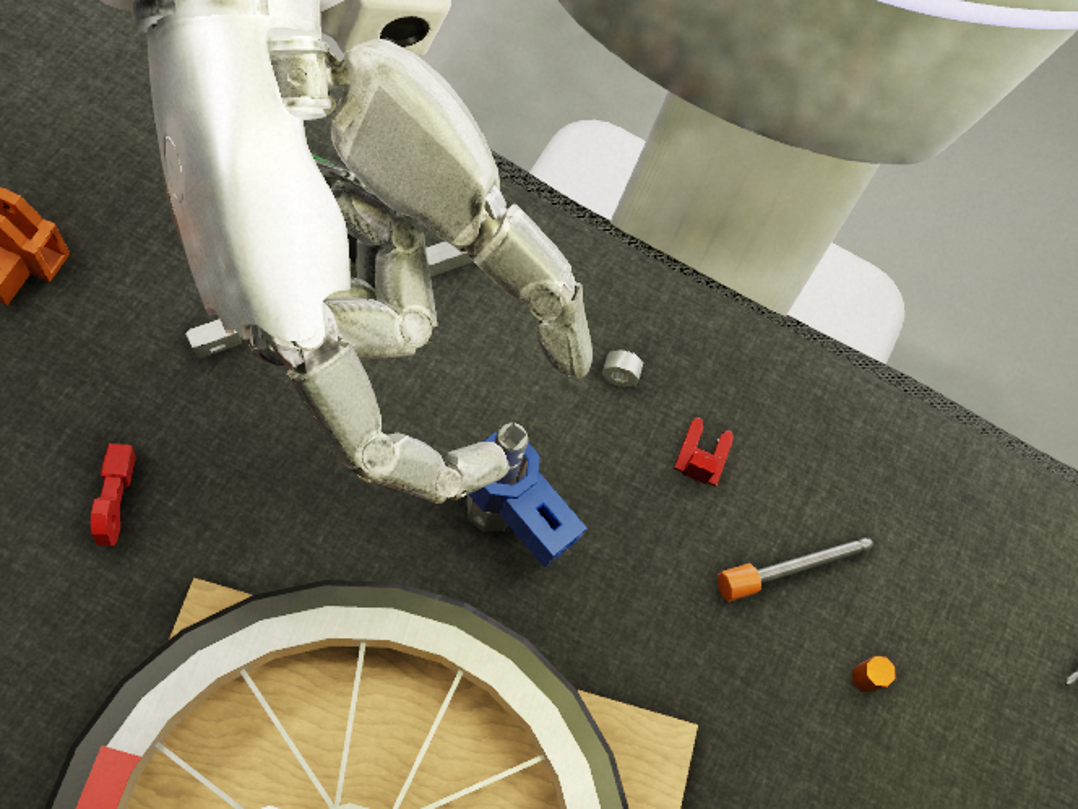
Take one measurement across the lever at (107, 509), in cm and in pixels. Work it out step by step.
Real size ≈ 5.8 cm
Opposite edges: (100, 545), (122, 445)
Size in the image = √((122 − 100)² + (545 − 445)²) = 102 px
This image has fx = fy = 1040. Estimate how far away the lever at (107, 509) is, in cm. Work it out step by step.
Depth = focal length × real size / size in the image = 1040 × 5.8 / 102 = 59.1 cm
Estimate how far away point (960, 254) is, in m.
1.667
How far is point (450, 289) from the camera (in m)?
0.646
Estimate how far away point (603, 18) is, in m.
0.521
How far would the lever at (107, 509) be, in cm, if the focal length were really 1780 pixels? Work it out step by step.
Depth = focal length × real size / size in the image = 1780 × 5.8 / 102 = 101.2 cm
